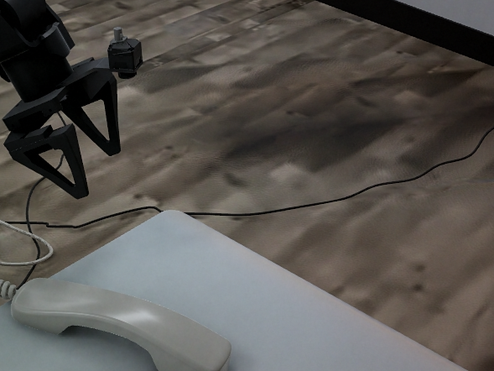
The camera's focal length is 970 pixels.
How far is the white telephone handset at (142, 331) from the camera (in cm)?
90.1
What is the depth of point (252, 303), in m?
0.949
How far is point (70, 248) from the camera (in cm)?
225.9
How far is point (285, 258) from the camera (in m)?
2.311
